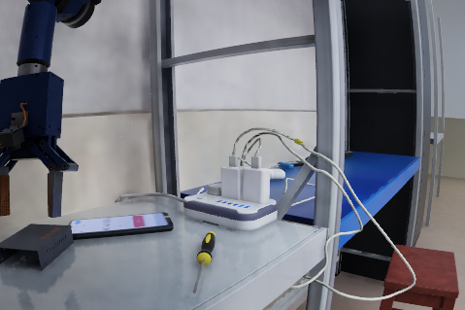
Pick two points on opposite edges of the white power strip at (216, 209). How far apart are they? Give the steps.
True span ≈ 15.4 cm
Endpoints: (183, 206), (276, 217)
Span in pixels = √((276 − 183)² + (217 − 206)²) = 94 px
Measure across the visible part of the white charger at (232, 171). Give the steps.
True span ≈ 7.2 cm
Endpoints: (229, 199), (234, 155)
Span in pixels = √((234 − 229)² + (199 − 155)²) = 44 px
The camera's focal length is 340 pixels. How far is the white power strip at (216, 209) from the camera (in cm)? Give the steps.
Distance = focal length × true span ÷ span in pixels = 340 × 15.4 ÷ 94 = 55.7 cm
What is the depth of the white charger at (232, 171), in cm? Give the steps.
Distance = focal length × true span ÷ span in pixels = 340 × 7.2 ÷ 44 = 55.6 cm
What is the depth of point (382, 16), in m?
1.390
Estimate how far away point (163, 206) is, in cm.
63.6
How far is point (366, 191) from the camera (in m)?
0.751
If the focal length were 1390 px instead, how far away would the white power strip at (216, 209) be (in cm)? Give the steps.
Distance = focal length × true span ÷ span in pixels = 1390 × 15.4 ÷ 94 = 227.7 cm
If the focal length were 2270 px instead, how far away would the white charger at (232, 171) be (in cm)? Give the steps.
Distance = focal length × true span ÷ span in pixels = 2270 × 7.2 ÷ 44 = 371.5 cm
